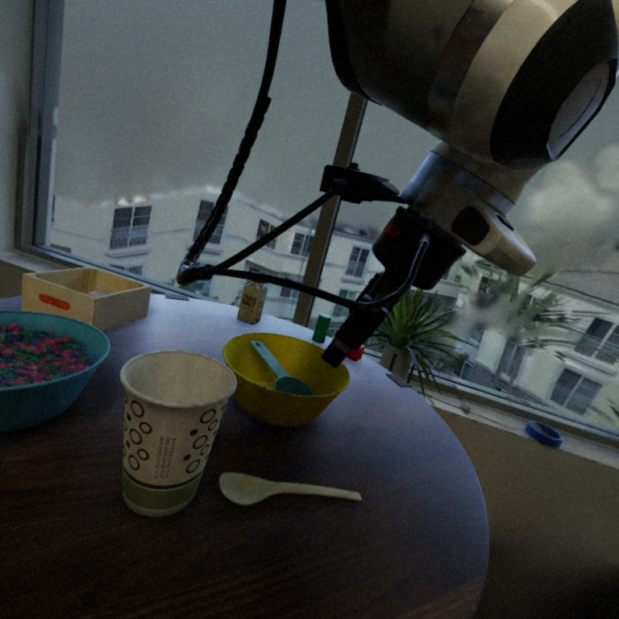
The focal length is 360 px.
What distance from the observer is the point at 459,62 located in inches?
7.74

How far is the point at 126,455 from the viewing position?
27.5 cm

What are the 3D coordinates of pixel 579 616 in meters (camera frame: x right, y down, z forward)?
(0.844, 0.960, 1.112)

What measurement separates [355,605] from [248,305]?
1.885 feet

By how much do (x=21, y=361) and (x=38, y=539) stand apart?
21.0 centimetres

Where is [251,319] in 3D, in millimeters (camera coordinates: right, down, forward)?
(-126, 22, 768)

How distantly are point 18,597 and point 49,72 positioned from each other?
5.915 ft

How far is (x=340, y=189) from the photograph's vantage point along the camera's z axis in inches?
10.38

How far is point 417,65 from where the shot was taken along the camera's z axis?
0.214m

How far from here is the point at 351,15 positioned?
22.5 cm

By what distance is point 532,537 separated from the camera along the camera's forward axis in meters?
1.098

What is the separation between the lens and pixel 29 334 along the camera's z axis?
40.7cm

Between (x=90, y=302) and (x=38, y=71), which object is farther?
(x=38, y=71)

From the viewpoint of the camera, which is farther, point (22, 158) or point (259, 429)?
point (22, 158)

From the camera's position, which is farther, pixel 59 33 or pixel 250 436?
pixel 59 33

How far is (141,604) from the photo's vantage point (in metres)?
0.227

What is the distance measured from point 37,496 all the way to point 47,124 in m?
1.682

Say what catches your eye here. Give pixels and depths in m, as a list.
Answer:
- spoon (239,485): 0.335 m
- blue bowl (56,400): 0.331 m
- seasoning jar (247,310): 0.766 m
- cup (169,380): 0.322 m
- potted green plant (407,315): 1.097 m
